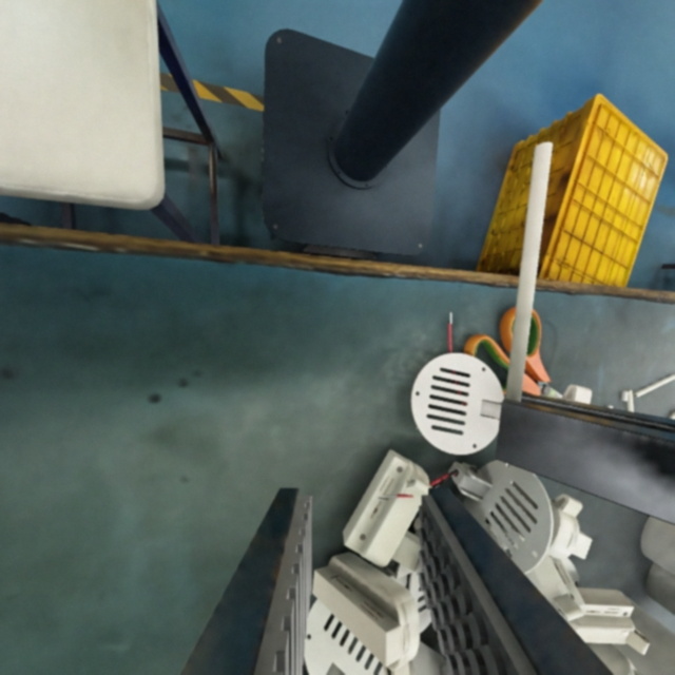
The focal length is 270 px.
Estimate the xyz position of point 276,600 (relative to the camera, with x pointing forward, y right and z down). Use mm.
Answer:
(38, -8, 37)

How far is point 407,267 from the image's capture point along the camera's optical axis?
22.6cm

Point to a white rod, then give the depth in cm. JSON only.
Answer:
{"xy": [541, 181], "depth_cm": 9.7}

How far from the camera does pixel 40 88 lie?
1.041 ft

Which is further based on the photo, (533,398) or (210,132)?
(210,132)

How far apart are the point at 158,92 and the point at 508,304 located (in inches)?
20.61

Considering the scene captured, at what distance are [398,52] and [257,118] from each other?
0.666 metres

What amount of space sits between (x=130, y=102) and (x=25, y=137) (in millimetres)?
124

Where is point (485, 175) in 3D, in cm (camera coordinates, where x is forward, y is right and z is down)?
(120.0, 65.9, -72.0)

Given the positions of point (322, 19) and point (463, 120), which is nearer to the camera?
point (322, 19)

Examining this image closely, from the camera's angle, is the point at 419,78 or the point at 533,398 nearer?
the point at 533,398

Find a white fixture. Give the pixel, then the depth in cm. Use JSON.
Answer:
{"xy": [506, 485], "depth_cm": 23.0}

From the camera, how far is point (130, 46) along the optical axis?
13.33 inches

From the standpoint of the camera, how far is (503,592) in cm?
3.8

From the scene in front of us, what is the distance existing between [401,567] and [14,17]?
69.7 cm

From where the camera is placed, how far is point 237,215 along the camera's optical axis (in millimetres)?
924

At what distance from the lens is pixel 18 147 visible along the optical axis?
1.043 ft

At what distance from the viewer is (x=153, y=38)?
353 mm

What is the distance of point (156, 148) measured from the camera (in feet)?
1.194
